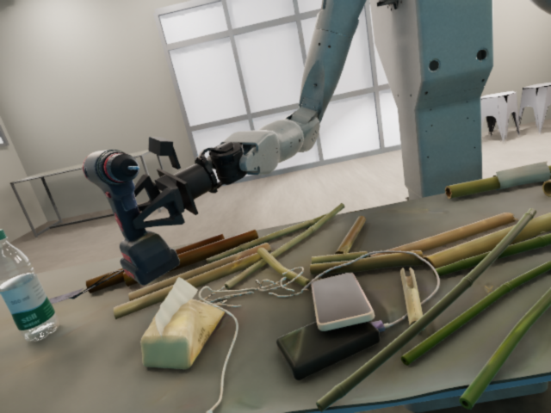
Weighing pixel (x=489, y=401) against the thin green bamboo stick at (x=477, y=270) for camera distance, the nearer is the thin green bamboo stick at (x=477, y=270).
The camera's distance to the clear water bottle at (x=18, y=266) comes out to 61.3 centimeters.
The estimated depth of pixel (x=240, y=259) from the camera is 76.9 centimeters.
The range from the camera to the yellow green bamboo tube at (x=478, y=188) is 86.5 centimeters.
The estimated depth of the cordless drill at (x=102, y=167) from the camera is 46.6 centimeters.
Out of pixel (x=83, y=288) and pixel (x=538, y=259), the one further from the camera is pixel (x=83, y=288).
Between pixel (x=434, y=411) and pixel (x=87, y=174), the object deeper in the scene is pixel (x=434, y=411).
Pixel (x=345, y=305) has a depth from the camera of 49.6 centimeters.
